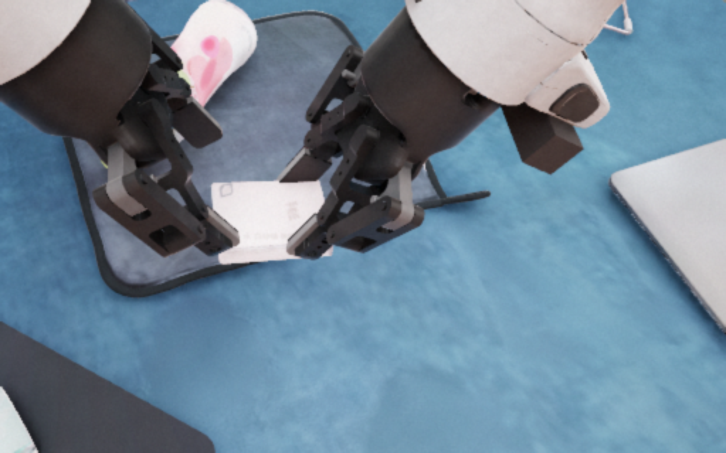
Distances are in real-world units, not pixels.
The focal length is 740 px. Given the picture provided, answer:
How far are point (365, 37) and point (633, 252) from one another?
356 millimetres

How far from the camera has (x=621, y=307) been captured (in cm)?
62.2

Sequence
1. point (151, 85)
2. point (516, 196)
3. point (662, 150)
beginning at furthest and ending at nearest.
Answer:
point (662, 150) → point (516, 196) → point (151, 85)

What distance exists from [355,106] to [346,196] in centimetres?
5.2

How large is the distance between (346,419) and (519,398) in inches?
5.27

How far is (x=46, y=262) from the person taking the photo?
1.915 ft

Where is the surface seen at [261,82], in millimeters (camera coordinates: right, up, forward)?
(-99, 141, 724)

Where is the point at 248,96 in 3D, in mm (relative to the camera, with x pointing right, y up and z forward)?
(-110, 125, 710)

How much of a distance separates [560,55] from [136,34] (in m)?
0.202

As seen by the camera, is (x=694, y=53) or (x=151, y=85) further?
(x=694, y=53)

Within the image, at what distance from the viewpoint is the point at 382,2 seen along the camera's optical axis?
83.3 centimetres

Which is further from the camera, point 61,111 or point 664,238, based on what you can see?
point 664,238

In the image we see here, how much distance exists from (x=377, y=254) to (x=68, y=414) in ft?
0.877

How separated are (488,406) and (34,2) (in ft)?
1.351

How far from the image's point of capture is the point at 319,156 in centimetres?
48.7

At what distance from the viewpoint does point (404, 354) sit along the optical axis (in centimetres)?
57.2

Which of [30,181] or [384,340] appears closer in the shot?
[384,340]

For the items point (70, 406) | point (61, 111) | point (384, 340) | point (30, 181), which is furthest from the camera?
point (30, 181)

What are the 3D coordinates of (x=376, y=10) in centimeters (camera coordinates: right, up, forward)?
(1.5, 24.1, 82.3)

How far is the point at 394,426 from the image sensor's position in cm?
53.6

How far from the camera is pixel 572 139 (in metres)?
0.410

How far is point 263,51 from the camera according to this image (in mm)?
751

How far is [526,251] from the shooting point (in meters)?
0.646
